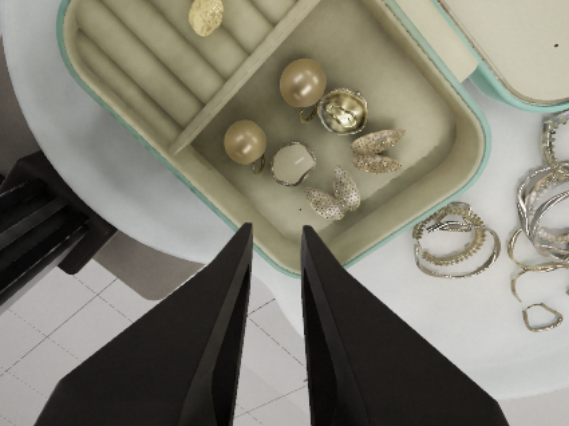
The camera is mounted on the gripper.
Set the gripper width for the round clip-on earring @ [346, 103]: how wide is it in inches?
0.8 in
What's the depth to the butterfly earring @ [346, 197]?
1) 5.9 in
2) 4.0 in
1
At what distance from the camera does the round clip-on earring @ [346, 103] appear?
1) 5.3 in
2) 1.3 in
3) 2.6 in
1
